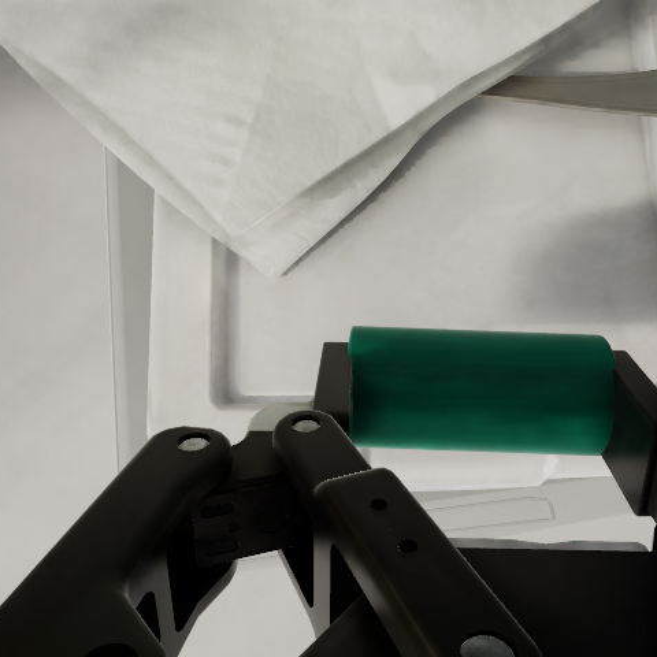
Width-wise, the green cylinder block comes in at 2.8 centimeters.
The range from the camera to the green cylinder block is 15.1 centimeters.
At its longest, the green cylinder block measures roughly 5.7 centimeters.
